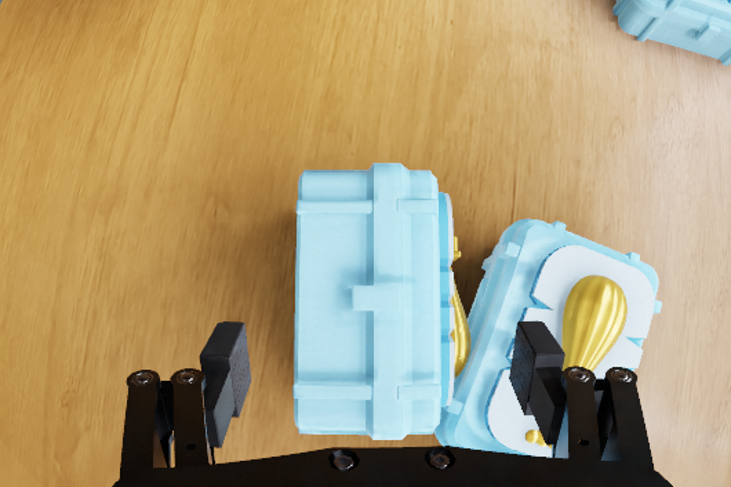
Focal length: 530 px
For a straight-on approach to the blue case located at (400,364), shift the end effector 7 millimeters to the right and 21 millimeters down.
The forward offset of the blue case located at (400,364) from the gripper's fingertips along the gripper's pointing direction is 28 millimeters.
